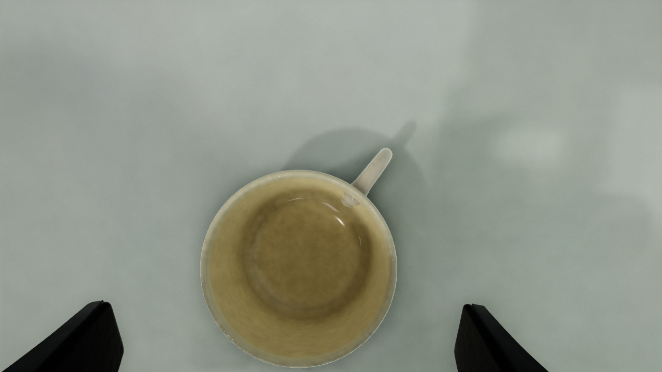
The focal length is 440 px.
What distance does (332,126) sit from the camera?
6.50 inches

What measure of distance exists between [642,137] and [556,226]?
4.6cm

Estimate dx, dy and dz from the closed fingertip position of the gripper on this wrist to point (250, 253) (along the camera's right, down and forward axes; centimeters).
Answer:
(-1.7, -1.5, 3.5)

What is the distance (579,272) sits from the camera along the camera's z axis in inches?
6.40

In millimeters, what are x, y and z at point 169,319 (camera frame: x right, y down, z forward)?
(-60, 49, 163)

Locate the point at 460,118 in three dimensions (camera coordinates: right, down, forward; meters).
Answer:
(0.048, -0.025, 0.165)

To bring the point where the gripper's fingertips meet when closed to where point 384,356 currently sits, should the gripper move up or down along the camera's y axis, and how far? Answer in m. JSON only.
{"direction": "down", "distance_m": 0.023}

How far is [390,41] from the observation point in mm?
166

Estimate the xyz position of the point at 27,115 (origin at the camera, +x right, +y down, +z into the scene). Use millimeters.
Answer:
(-114, -26, 166)

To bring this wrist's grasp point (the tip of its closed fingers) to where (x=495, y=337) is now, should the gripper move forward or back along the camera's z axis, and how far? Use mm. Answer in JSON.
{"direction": "back", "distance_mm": 18}

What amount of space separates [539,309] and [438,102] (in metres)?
0.09

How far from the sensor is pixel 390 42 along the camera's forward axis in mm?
166

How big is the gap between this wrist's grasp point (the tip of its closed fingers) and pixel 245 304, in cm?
2.8

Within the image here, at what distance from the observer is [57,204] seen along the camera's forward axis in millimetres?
165

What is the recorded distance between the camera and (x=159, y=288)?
0.16 meters

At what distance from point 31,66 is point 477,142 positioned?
17.0 centimetres

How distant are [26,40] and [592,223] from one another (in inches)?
8.76

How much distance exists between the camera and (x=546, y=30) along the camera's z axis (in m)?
0.17

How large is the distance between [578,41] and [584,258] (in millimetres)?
81

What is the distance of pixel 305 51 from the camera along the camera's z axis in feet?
0.55

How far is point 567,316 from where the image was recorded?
162 mm
